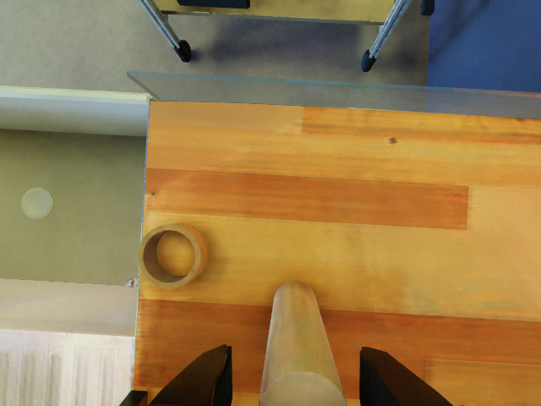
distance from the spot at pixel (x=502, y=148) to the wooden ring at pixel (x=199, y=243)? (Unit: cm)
21.3 centimeters.

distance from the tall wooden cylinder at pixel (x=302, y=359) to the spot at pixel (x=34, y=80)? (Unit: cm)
106.5 centimeters.

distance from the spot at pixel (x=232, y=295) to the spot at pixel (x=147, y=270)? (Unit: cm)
5.6 centimeters.

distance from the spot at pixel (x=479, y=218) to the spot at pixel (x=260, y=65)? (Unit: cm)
71.6 centimeters.

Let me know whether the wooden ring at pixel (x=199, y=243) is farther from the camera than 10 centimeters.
Yes.

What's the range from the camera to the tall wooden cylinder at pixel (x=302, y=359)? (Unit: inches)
3.1 inches.

